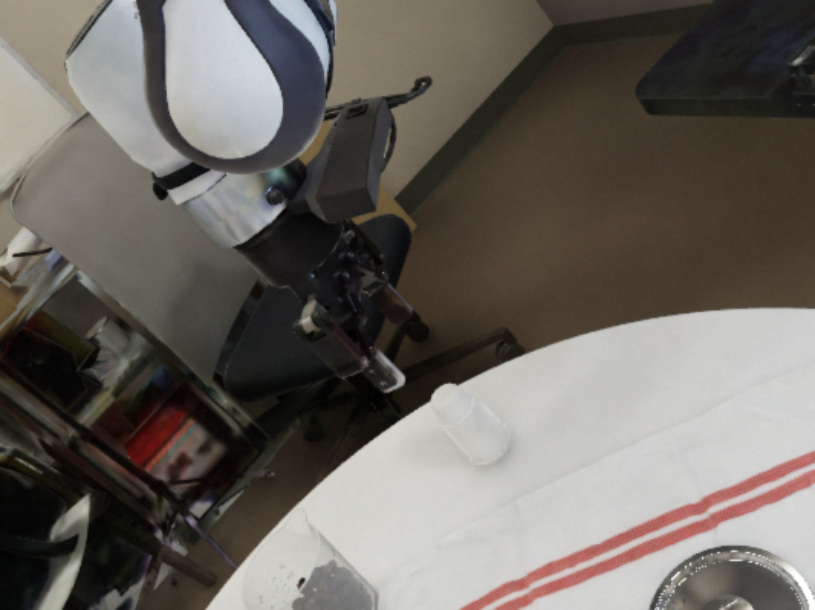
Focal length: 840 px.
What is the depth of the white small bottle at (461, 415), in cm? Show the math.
Actual span ≈ 8.0 cm
Edges: (435, 390), (502, 456)
Span in the image = √((502 − 435)² + (456 − 390)²) = 94 px
Depth = focal length × actual span / span in the image = 840 × 8.0 / 94 = 71.5 cm
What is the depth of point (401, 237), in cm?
184.0
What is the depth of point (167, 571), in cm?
237.8
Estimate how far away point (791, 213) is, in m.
1.751
